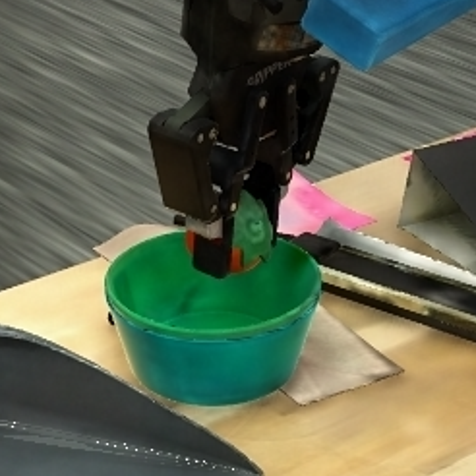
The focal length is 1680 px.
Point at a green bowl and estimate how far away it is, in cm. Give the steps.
Pixel: (215, 339)
Endpoints: (110, 311), (309, 327)
Apparent span = sqrt((309 - 110)**2 + (327 - 311)**2) = 200 px
Real span ~ 10.8 cm
Distance = focal length * real span / apparent span = 1680 * 10.8 / 200 = 90.7 cm
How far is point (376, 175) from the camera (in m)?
1.182
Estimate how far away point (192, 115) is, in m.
0.821
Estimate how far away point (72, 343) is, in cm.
98.1
